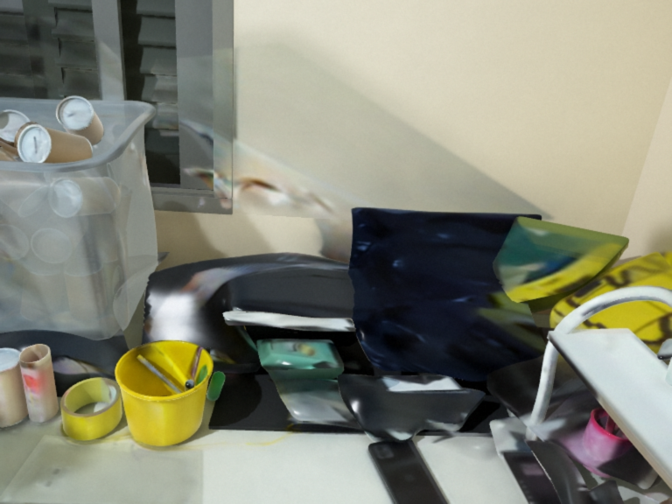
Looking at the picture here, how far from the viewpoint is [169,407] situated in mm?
874

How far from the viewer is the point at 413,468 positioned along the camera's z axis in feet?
3.00

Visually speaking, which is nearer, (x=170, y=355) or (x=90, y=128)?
(x=170, y=355)

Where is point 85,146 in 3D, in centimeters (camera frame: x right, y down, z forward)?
(-42.4, -17.8, 99.0)

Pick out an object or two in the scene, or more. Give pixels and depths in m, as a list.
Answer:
- green rounded rod (214, 395): 1.002 m
- black phone (406, 472): 0.905 m
- small open cardboard tube (41, 404): 0.934 m
- yellow tape roll (101, 419): 0.916 m
- brown cylinder (87, 122): 1.063 m

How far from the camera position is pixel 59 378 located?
979mm

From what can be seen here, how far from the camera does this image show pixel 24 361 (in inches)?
35.40

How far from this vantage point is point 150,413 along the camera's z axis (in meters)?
0.88

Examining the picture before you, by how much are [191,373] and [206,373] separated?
0.05m

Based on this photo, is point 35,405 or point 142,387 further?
point 142,387

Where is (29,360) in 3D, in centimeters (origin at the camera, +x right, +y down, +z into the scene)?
(-49.2, 17.3, 93.9)

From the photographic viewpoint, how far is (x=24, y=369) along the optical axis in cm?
90.3

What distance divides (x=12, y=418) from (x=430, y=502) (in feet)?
2.18

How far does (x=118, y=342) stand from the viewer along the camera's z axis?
1017mm

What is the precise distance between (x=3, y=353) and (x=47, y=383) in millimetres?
88

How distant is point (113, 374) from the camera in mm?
1011

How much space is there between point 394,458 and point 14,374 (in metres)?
0.61

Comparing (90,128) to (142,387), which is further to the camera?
(90,128)
